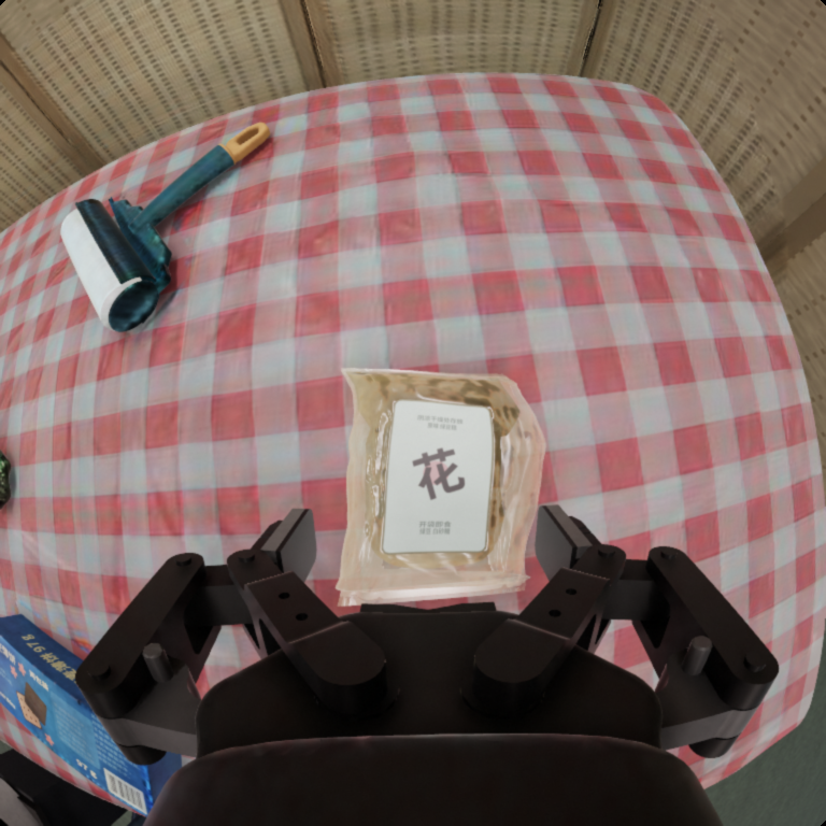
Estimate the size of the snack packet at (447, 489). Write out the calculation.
Actual span ≈ 9.6 cm
Endpoints: (346, 487), (539, 492)
Span in pixels = √((539 - 346)² + (492 - 487)²) = 193 px
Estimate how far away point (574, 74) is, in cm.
53.9
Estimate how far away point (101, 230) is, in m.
0.237
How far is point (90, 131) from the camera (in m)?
0.427
